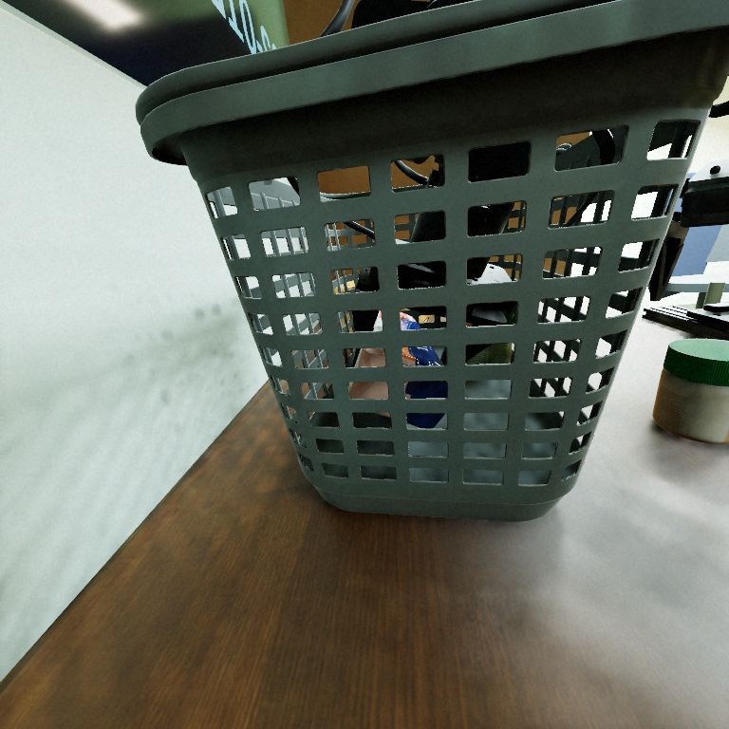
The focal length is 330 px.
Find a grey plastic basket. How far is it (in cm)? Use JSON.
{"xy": [407, 105], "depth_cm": 13.6}
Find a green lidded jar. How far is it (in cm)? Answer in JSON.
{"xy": [706, 416], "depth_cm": 29.8}
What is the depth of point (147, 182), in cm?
31.9
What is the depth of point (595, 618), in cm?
18.4
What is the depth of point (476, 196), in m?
0.147
